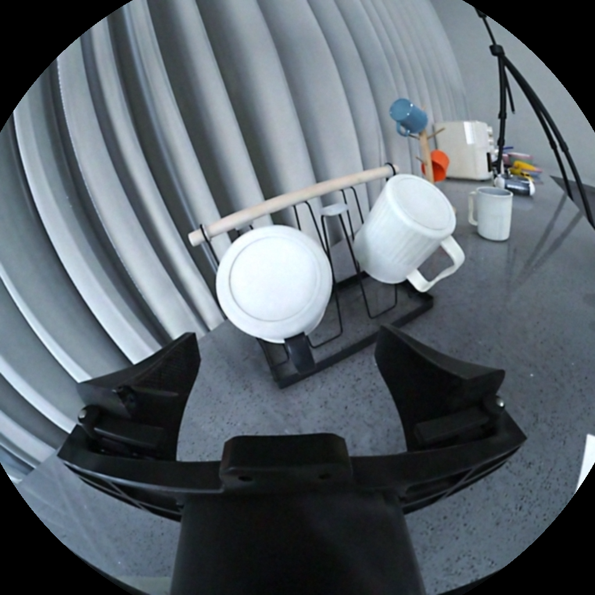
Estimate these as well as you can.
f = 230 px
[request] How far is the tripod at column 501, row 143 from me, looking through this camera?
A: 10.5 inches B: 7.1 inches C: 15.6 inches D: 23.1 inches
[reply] D
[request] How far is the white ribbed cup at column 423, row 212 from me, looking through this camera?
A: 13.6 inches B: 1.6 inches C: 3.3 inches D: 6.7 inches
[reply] D
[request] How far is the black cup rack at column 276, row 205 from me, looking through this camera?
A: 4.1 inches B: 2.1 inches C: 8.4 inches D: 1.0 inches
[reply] C
